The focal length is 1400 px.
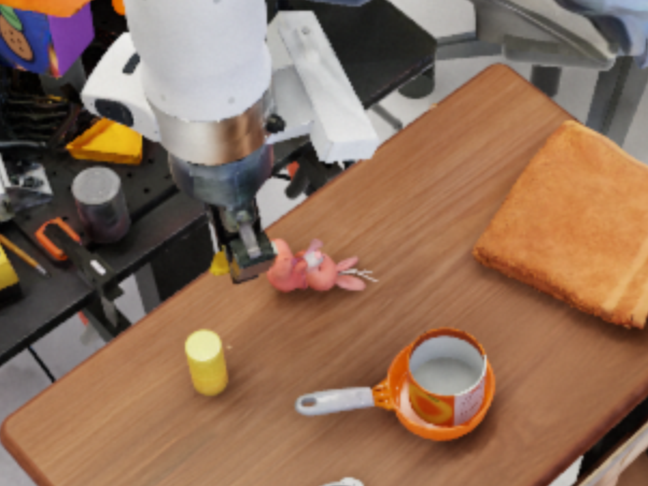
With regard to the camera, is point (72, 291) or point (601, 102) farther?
point (601, 102)

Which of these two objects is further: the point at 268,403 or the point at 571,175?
the point at 571,175

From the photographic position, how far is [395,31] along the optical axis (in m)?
1.47

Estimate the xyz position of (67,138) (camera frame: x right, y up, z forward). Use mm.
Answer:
(-247, 101, 1377)

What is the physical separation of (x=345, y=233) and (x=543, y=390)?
235mm

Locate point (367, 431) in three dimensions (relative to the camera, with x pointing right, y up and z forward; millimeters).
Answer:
(36, -157, 1163)

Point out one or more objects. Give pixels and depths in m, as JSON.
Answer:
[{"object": "orange toy pan", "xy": [332, 398], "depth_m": 1.137}, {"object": "orange folded towel", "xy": [571, 201], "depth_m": 1.256}]

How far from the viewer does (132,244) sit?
133.3 cm

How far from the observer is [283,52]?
1.01 m

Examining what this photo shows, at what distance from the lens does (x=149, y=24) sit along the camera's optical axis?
2.826 ft

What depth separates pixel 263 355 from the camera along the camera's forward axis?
47.53 inches

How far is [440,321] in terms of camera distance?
1.22 m

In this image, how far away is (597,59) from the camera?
1812mm

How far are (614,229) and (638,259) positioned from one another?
35mm

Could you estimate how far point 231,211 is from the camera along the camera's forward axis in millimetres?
1016

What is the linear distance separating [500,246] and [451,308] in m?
0.07

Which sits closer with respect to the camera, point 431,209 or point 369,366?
point 369,366

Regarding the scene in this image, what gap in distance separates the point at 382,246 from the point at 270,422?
201mm
